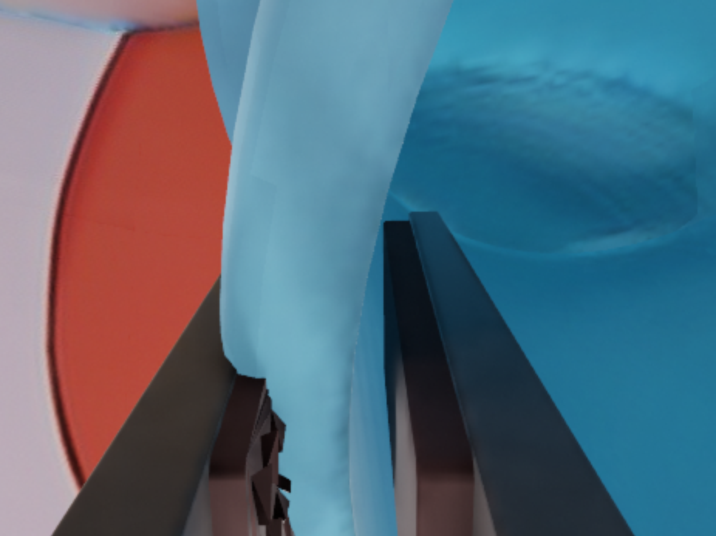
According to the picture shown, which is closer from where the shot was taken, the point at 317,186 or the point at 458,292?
the point at 317,186

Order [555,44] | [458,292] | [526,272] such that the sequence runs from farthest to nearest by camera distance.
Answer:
[526,272] > [555,44] > [458,292]

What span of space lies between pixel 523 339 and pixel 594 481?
0.496 ft

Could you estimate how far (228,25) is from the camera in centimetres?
12.4

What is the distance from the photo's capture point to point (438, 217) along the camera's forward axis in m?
0.092

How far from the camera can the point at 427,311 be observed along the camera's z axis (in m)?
0.065

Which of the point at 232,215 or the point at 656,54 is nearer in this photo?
the point at 232,215

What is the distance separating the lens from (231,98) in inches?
5.25

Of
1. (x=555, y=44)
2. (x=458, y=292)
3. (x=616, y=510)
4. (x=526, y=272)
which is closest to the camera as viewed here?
(x=616, y=510)

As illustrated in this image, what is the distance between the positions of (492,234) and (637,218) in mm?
41

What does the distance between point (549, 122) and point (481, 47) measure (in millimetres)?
28

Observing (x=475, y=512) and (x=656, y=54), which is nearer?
(x=475, y=512)

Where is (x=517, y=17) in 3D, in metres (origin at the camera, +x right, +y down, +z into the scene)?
(0.035, -0.056, 0.185)

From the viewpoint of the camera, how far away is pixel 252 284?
5.0cm

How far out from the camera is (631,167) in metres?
0.214

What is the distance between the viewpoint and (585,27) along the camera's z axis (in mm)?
189

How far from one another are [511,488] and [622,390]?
157 millimetres

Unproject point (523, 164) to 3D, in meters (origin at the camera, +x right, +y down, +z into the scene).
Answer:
(0.041, -0.026, 0.206)

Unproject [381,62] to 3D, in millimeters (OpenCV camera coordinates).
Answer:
(1, -11, 43)

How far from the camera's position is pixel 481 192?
0.208 meters

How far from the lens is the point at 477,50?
7.36 inches

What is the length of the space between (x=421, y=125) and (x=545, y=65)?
1.24 inches

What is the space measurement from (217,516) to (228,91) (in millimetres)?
100
